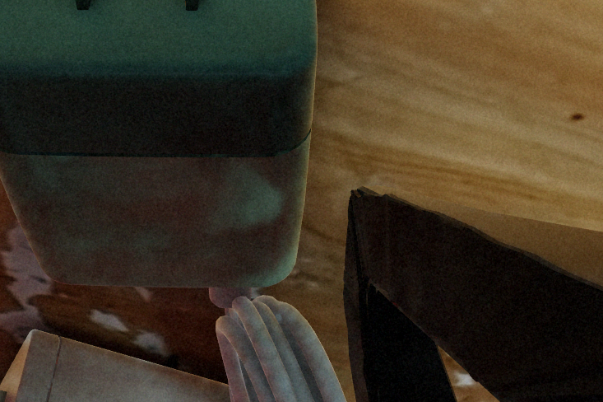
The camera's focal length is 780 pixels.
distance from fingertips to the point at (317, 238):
55 millimeters.
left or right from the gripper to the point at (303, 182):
Right.
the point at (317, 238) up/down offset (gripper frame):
Down 23 millimeters.
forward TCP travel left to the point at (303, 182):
7 millimeters.
